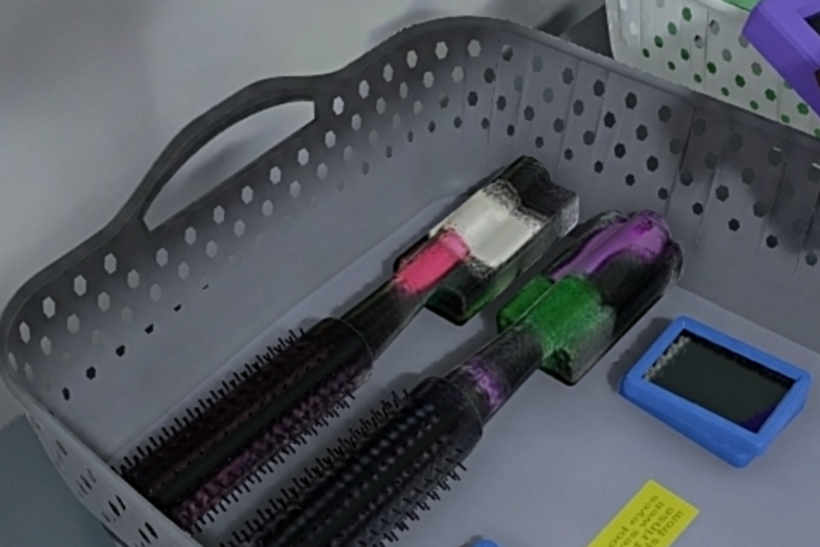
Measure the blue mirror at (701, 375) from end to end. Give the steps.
Actual span ~ 5.3 cm
Edges: (649, 349), (788, 418)
Span in pixels = sqrt((788 - 649)**2 + (418 - 349)**2) = 155 px
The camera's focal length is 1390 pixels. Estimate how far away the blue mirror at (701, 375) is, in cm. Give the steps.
Depth = focal length * actual span / span in pixels = 1390 * 5.3 / 155 = 47.5 cm
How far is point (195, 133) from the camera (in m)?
0.482
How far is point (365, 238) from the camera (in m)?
0.565
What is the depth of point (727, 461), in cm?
47.0
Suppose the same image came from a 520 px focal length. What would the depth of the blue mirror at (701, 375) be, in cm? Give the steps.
Depth = focal length * actual span / span in pixels = 520 * 5.3 / 155 = 17.8 cm
